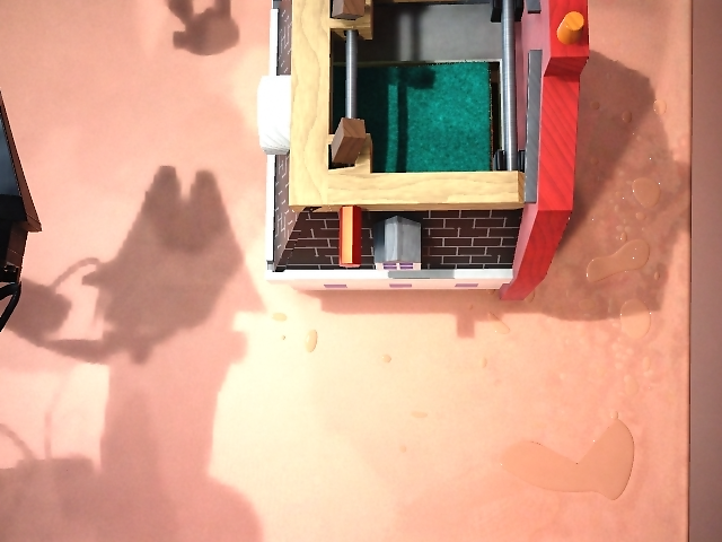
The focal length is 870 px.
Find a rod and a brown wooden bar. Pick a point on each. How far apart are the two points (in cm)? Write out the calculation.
Rod: at (352, 238), depth: about 37.8 cm
Brown wooden bar: at (344, 143), depth: about 36.7 cm
Offset in the image plane: about 4.0 cm
Depth offset = 37.8 - 36.7 = 1.1 cm
Straight-line distance = sqrt(offset in the image plane^2 + depth offset^2) = sqrt(4.0^2 + 1.1^2) = 4.1 cm
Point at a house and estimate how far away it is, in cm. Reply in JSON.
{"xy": [549, 90], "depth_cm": 33.4}
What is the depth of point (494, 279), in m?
0.445
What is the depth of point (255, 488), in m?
0.508
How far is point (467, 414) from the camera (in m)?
0.507
